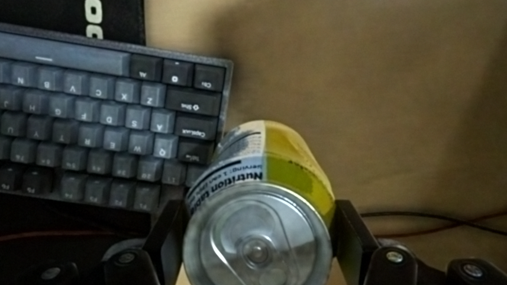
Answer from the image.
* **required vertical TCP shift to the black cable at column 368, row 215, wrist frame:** 3.0 inches down
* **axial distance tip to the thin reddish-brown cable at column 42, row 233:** 5.0 inches
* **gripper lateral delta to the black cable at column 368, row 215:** 4.0 inches right
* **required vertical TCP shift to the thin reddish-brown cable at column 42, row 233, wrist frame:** 3.4 inches down
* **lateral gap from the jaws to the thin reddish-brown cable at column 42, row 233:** 7.4 inches left
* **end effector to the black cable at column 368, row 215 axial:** 5.5 inches
